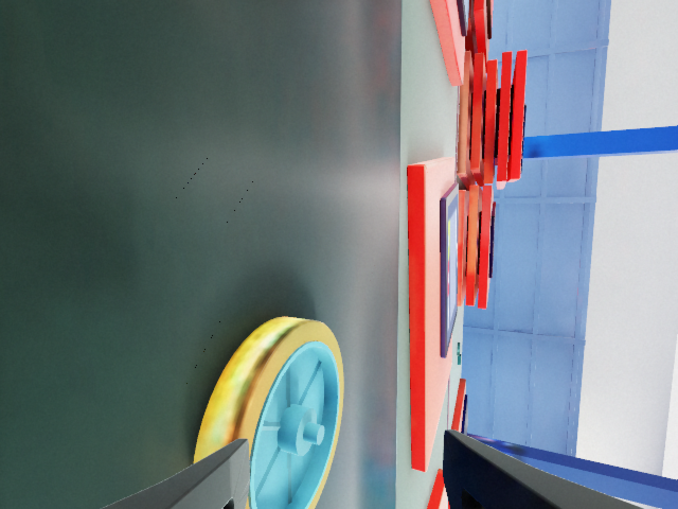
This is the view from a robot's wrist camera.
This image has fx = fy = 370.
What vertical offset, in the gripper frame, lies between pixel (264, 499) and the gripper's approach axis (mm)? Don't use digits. fifty-four millimetres down
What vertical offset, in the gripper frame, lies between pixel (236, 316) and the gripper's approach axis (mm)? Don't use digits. twenty-four millimetres up
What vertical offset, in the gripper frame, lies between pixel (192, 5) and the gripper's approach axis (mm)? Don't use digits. one hundred thirty-two millimetres up
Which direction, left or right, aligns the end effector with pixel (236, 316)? left
